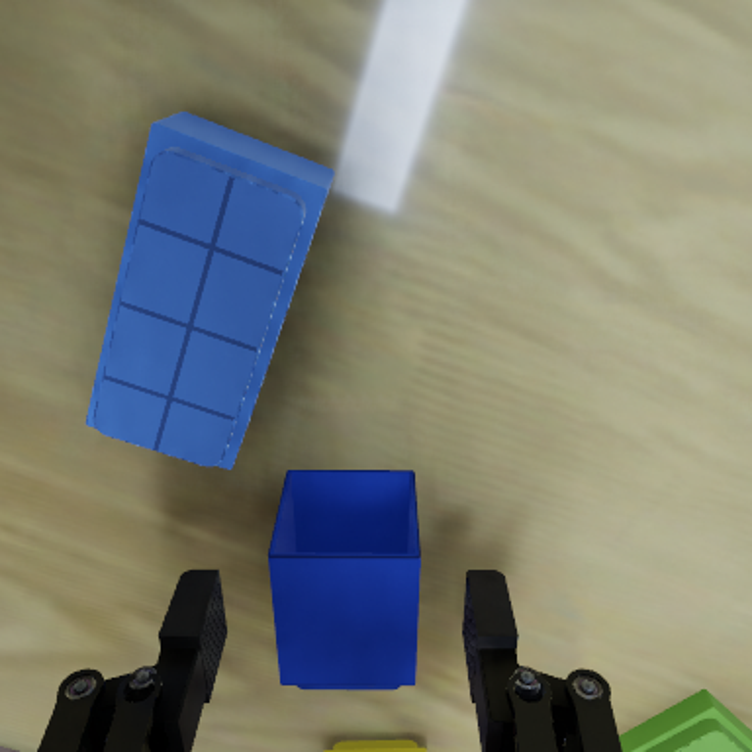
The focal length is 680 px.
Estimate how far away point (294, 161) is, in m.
0.129
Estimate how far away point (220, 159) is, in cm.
11.7
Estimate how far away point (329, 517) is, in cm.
17.3
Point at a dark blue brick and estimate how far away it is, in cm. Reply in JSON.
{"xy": [343, 541], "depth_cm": 17.6}
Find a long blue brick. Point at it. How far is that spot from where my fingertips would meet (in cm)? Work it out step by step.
Where the fingertips would meet: pixel (343, 615), depth ≈ 14.2 cm
Long blue brick: pixel (202, 216), depth ≈ 11.7 cm
Ahead = object depth − fingertip depth = 11.7 − 14.2 = -2.5 cm
Right of the fingertips ≈ -2.3 cm
Down from the fingertips ≈ -7.8 cm
Total distance = √(ahead² + right² + down²) = √((-2.5)² + (-2.3)² + (-7.8)²) = 8.5 cm
